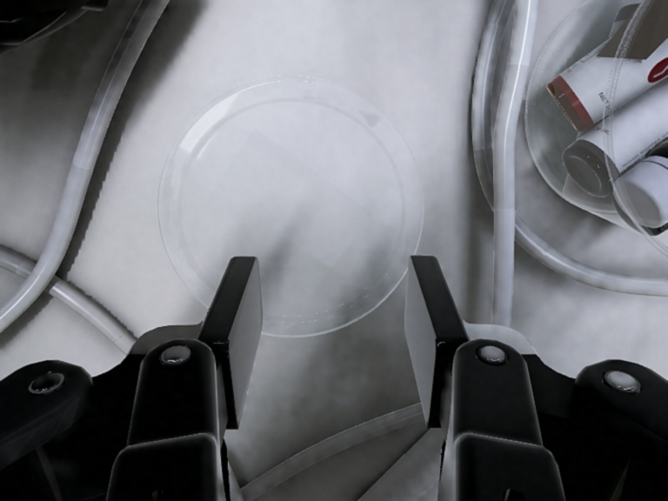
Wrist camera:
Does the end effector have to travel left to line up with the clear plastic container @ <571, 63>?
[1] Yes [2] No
2
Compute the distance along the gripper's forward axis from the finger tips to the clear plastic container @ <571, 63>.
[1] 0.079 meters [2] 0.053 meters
1
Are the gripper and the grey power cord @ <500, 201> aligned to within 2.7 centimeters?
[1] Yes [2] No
2
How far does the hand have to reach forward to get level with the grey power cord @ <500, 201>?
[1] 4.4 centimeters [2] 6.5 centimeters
2
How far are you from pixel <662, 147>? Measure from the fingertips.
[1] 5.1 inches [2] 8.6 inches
1
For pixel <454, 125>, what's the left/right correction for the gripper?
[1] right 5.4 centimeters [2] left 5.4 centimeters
1
